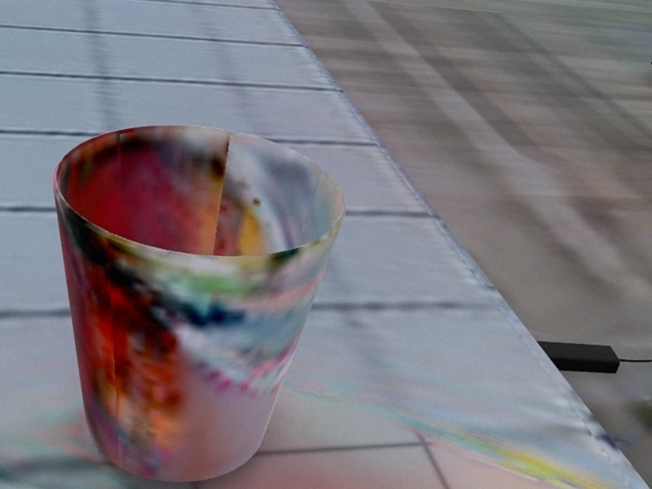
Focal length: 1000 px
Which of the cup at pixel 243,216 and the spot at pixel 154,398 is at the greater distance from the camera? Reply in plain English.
The cup at pixel 243,216 lies farther out.
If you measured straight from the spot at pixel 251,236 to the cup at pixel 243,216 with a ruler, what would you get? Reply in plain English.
My estimate is 0.6 cm.
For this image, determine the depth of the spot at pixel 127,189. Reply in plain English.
About 26.9 cm from the camera.
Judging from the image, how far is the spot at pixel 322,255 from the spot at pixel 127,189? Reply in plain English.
About 6.6 cm apart.
